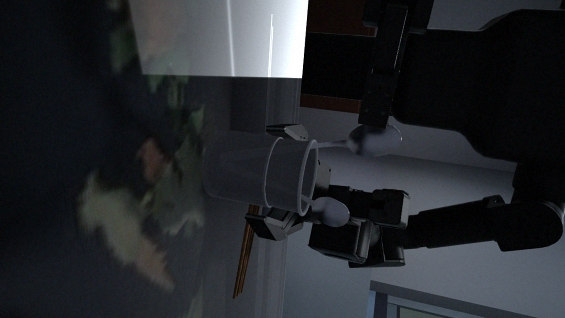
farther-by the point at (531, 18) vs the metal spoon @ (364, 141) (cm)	22.3
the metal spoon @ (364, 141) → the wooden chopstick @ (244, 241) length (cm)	26.5
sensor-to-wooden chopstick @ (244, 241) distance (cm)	56.2
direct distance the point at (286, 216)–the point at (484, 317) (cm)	133.2
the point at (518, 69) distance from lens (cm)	62.2
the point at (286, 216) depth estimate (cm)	45.1
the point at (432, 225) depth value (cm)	81.7
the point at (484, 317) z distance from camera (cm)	142.3
